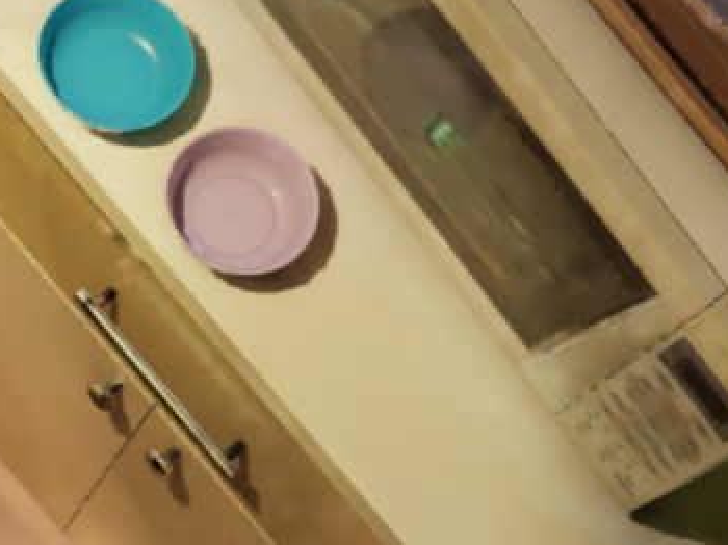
(1) Say the depth of the cream microwave at <614, 213>.
Solution: approximately 140 centimeters
(2) how far apart the pink bowl at <265, 200> and the spot at pixel <296, 244>
Solution: approximately 5 centimeters
(3) Which is nearer in depth, the spot at pixel <604, 350> or the spot at pixel <34, 385>?
Solution: the spot at pixel <604, 350>
(4) How far off is the pink bowl at <265, 200> from whoever took this picture?
Solution: approximately 165 centimeters
(5) If I'm looking through this camera, how far away is the spot at pixel <373, 535>?
Solution: approximately 164 centimeters
